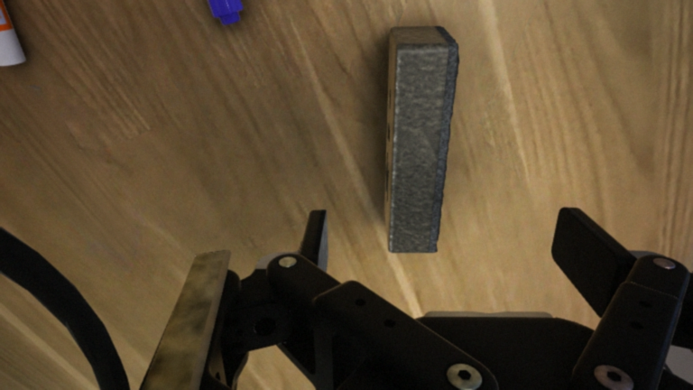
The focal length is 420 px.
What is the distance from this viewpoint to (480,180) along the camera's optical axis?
11.26 inches

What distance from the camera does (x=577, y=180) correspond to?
0.284 meters

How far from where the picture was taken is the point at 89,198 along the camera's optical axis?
0.996ft

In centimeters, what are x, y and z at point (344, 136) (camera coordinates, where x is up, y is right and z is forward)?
(3.8, -0.1, 27.2)

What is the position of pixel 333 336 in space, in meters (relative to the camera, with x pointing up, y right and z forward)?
(-0.032, -0.003, 0.094)

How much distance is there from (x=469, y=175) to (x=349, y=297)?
21.1 cm

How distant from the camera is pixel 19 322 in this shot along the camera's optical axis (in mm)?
377

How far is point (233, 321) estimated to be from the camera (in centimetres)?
10.9

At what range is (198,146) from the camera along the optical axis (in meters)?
0.279

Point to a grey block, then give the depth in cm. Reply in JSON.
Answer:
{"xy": [425, 119], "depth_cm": 21.1}

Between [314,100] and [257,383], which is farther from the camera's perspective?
[257,383]

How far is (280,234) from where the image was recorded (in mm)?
316

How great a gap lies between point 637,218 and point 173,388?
32.9cm

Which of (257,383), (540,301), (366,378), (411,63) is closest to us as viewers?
(366,378)

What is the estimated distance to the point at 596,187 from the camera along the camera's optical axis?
286mm

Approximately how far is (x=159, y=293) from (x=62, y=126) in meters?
0.152

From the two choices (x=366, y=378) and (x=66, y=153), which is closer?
(x=366, y=378)

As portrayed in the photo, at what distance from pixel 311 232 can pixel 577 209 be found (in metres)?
0.095
